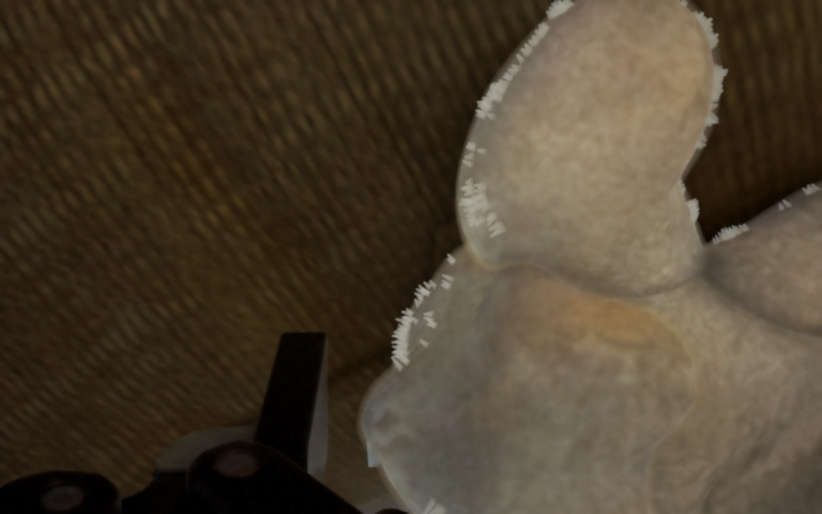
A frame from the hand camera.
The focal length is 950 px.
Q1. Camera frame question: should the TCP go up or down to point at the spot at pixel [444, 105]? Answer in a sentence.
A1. From the wrist cam's viewpoint, getting the tool on the spot at pixel [444, 105] means going up.

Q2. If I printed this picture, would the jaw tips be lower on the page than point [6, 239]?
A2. Yes.

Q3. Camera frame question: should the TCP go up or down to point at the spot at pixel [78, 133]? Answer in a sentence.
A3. From the wrist cam's viewpoint, getting the tool on the spot at pixel [78, 133] means going up.

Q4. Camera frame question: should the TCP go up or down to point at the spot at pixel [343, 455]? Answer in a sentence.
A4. From the wrist cam's viewpoint, getting the tool on the spot at pixel [343, 455] means going down.

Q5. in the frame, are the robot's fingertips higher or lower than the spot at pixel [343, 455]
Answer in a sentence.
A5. In the frame, the robot's fingertips appear higher than the spot at pixel [343, 455].

